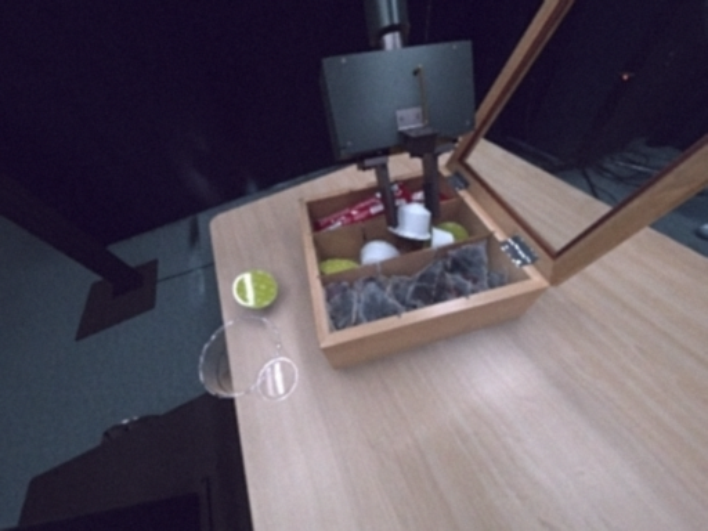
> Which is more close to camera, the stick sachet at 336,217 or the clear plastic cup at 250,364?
the clear plastic cup
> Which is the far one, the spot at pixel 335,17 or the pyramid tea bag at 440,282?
the spot at pixel 335,17
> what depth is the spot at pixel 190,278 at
1.284 m
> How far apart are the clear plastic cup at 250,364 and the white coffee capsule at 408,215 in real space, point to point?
0.244 m
